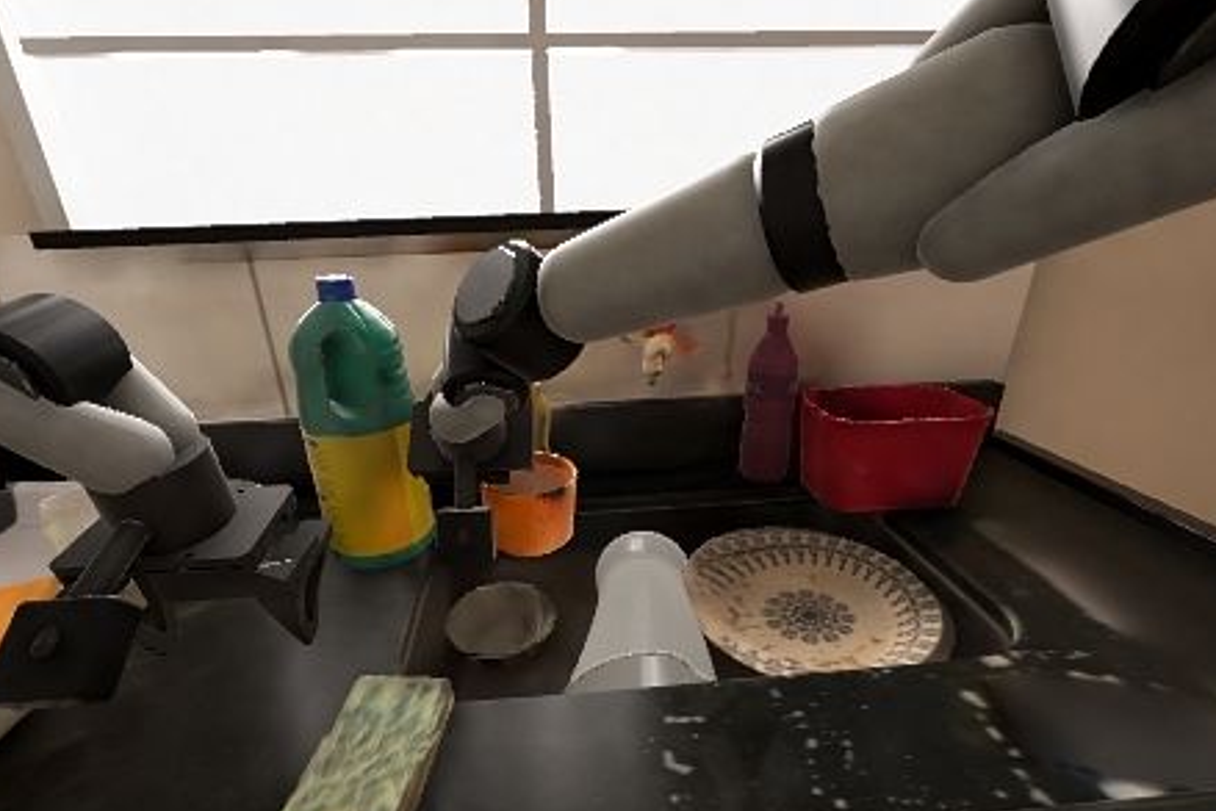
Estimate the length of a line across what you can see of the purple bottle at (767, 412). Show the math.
Real span ≈ 18.7 cm
Edges: (759, 481), (776, 338)
Span in pixels = √((776 - 759)² + (481 - 338)²) = 144 px
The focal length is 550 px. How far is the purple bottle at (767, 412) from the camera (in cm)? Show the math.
Distance = focal length · real span / span in pixels = 550 · 18.7 / 144 = 71.4 cm
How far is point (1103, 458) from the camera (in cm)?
89.1
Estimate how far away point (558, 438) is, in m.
0.755
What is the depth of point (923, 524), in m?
0.622
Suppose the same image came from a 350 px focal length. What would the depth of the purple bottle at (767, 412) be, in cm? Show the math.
Distance = focal length · real span / span in pixels = 350 · 18.7 / 144 = 45.5 cm
